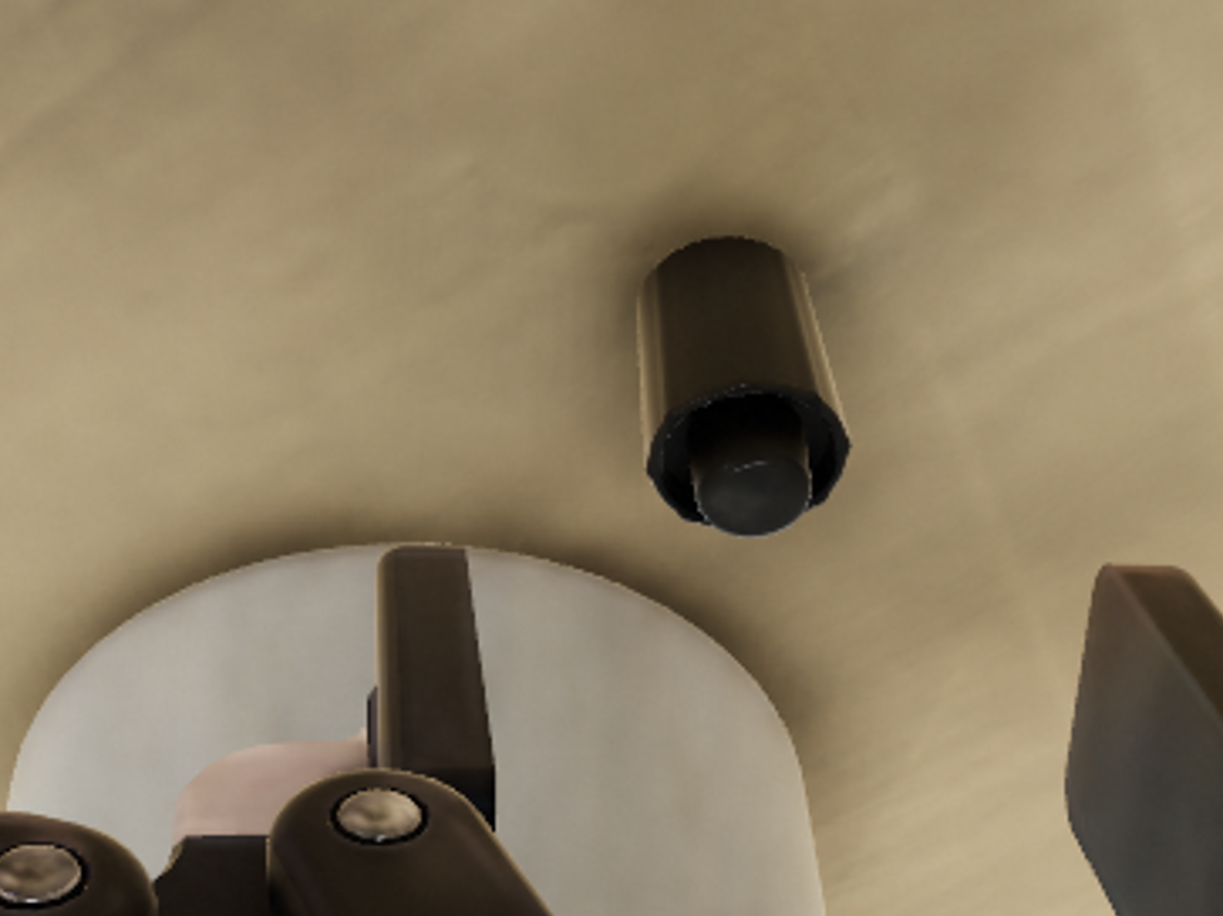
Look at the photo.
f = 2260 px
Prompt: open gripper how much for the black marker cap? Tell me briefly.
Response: roughly 0.7 inches

